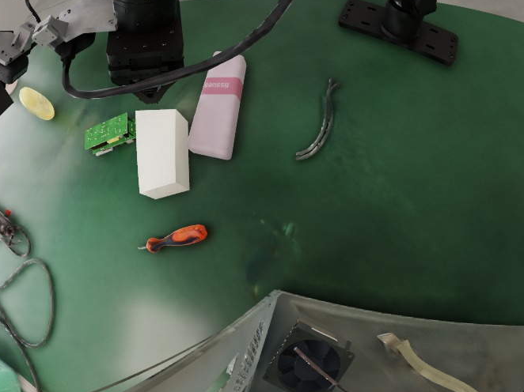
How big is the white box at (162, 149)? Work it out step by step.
Actual span: about 12.0 cm
Edge pixels: (161, 109), (164, 196)
Span in pixels = sqrt((164 - 161)^2 + (196 - 109)^2) = 87 px
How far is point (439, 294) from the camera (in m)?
0.28
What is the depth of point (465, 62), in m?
0.37
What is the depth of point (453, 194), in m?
0.32
